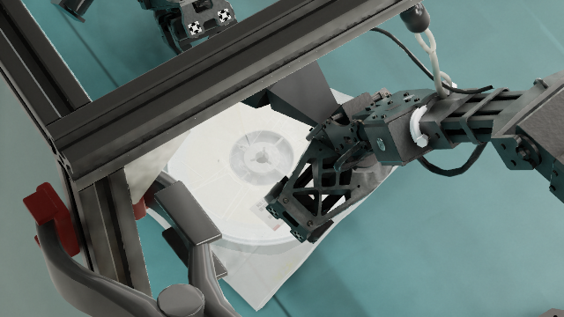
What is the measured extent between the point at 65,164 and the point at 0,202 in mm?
412

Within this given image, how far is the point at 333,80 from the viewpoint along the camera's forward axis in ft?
6.524

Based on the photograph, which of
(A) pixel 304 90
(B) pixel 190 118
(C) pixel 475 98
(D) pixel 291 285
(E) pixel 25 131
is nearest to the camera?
(B) pixel 190 118

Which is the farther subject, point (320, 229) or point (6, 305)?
point (320, 229)

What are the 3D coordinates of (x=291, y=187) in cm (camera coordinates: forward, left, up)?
(177.6, -0.8, -2.6)

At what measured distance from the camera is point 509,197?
190.7 cm

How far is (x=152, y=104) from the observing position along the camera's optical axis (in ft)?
2.466

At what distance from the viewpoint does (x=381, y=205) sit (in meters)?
1.910

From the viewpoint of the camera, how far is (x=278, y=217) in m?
1.800

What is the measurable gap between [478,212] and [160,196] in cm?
111.5

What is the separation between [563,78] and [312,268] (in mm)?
487

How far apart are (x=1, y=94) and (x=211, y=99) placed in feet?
0.700

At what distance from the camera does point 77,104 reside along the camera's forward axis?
0.753 m

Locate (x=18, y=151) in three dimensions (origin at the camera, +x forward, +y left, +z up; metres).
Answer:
(0.995, 0.128, 0.003)

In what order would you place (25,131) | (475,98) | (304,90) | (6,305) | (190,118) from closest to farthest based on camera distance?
(190,118) → (25,131) → (6,305) → (475,98) → (304,90)

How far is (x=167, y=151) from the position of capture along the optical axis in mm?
772

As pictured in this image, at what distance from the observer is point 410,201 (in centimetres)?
191.1

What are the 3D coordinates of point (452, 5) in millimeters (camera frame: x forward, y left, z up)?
(2029, -169, 152)

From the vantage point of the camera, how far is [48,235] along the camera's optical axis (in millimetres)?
809

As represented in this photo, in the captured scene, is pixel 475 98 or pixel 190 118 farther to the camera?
pixel 475 98

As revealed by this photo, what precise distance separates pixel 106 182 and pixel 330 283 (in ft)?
3.633

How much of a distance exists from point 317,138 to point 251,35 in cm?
101.0

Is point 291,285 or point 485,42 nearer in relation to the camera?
point 291,285
